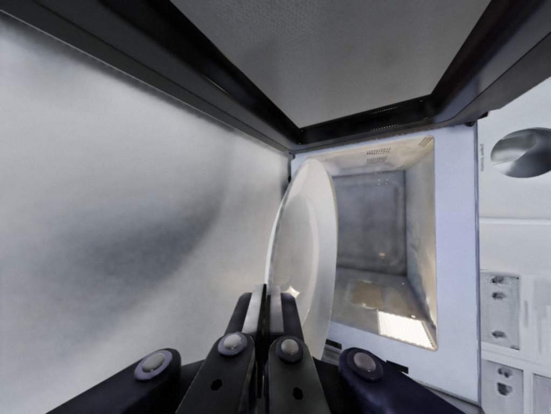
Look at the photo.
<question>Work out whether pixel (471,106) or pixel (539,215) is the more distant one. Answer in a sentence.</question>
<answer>Seen from the camera, of pixel (471,106) and pixel (539,215) the further one is pixel (539,215).</answer>
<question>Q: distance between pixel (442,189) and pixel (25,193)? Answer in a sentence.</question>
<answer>The straight-line distance between pixel (442,189) and pixel (25,193) is 0.356 m.</answer>
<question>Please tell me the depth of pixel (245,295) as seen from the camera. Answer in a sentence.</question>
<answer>Relative to the camera, pixel (245,295) sits at a depth of 0.083 m.</answer>
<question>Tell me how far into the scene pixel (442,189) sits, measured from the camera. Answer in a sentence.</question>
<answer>Along the camera's viewing axis, pixel (442,189) is 0.212 m out.</answer>
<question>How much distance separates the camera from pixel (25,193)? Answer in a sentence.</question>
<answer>Relative to the camera, pixel (25,193) sits at a depth of 0.077 m.</answer>
